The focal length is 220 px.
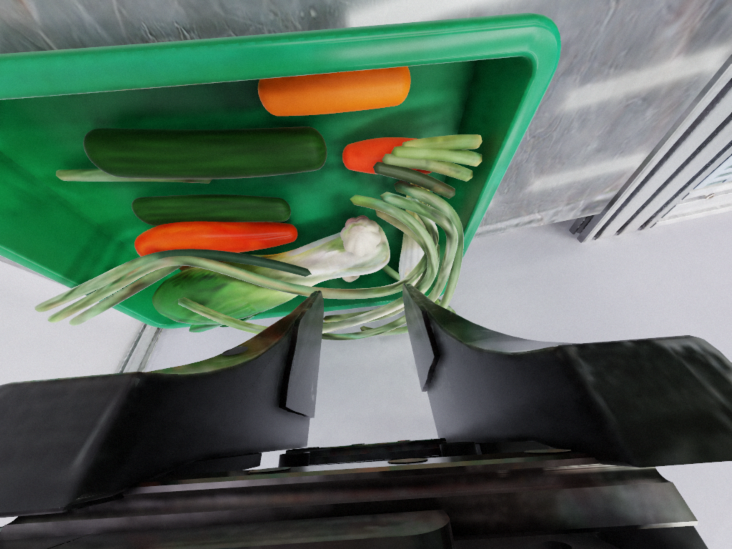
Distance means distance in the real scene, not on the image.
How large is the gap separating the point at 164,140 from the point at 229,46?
9.3 cm

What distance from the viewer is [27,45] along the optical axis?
124mm

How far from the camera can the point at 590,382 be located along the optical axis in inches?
1.11

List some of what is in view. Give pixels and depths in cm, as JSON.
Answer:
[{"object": "cucumber", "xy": [286, 144], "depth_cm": 15.1}, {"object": "courgette", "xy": [143, 210], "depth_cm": 18.8}, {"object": "garlic bulb", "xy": [360, 228], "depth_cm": 18.1}]

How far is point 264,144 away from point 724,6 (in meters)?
0.311

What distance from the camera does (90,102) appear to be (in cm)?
14.4

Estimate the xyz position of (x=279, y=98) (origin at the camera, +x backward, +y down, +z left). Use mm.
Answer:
(-125, -100, 49)

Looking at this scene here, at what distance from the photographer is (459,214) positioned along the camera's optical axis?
19.9 cm

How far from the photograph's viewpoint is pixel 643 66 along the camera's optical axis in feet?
0.533

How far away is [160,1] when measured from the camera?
0.117 m

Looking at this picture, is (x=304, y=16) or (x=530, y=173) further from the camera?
(x=530, y=173)

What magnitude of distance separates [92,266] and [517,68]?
366 mm

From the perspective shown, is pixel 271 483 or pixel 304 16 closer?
pixel 271 483

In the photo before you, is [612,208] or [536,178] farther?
[612,208]

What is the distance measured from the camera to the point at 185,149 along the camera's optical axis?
14.6 cm

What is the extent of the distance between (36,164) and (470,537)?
32.2 cm

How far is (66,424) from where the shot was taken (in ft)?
0.088

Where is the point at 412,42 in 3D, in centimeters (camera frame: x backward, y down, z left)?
(-9.5, -10.0, -2.0)
